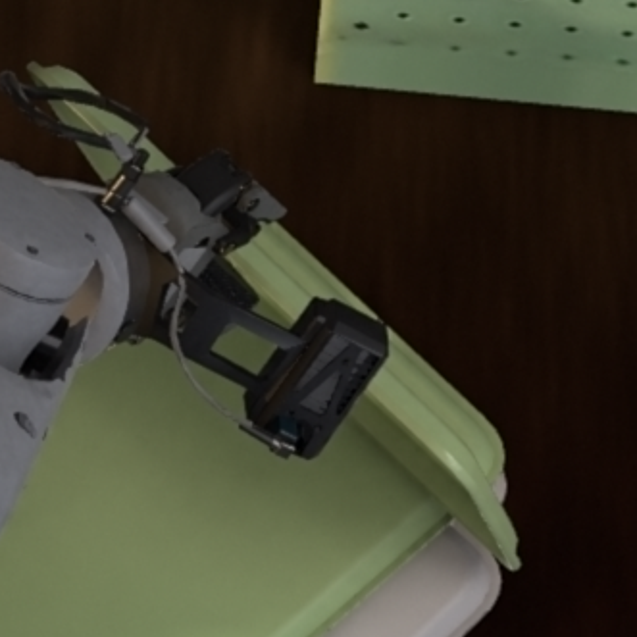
What's the depth of point (x=25, y=124) in this frame? Answer: Around 2.59 meters
Point (x=524, y=310) is how far from the camera? Answer: Around 2.56 meters
Check whether point (x=143, y=210) lies at a greater depth than point (x=291, y=528). Reply YES or NO. Answer: NO
Distance, point (x=151, y=586) to the green tray at (x=397, y=426)? Answer: Around 0.15 meters
What distance is the green tray at (x=397, y=426) from the camera at? Answer: Around 2.45 meters
So how far away from us is point (x=151, y=586) in this picture? Answer: Around 2.43 meters
